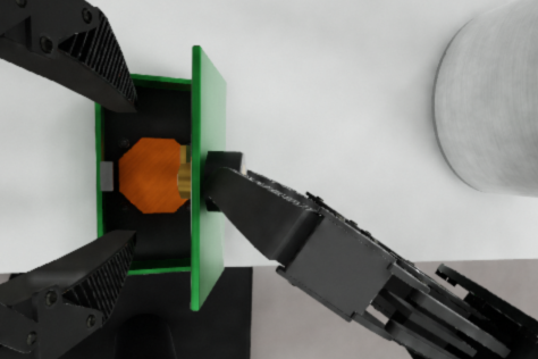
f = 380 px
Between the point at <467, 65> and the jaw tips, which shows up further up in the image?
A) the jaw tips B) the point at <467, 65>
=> B
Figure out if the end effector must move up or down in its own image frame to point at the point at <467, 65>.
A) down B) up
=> B
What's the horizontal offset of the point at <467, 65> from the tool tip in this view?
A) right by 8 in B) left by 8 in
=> A
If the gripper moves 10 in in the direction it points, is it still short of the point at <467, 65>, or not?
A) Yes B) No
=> B
